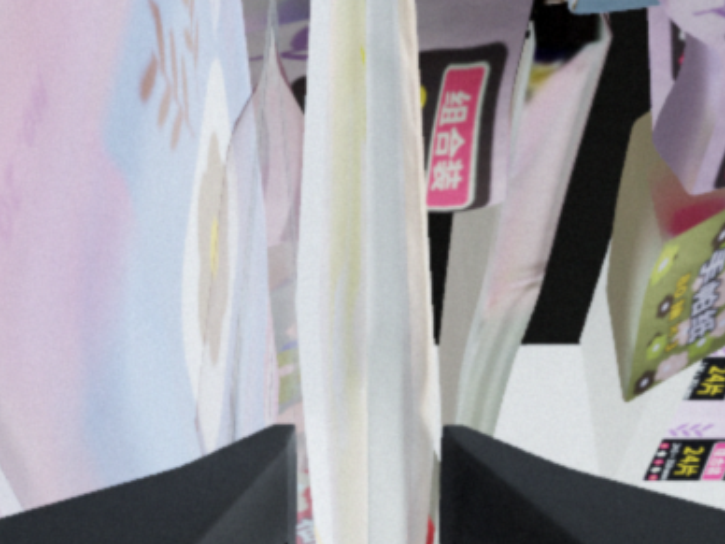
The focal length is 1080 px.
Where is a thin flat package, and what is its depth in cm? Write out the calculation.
Location: (337, 529)
Edge pixels: (301, 189), (366, 189)
Size in the image = 366 − 301 = 65 px
True size ≈ 1.3 cm
Depth = focal length × true size ÷ size in the image = 1080 × 1.3 ÷ 65 = 21.6 cm
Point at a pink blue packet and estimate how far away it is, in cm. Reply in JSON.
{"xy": [70, 101], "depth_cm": 16.6}
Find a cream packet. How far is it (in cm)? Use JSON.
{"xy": [387, 167], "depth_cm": 21.7}
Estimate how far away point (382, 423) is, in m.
0.190
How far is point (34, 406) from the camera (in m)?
0.148
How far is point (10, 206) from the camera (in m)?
0.138
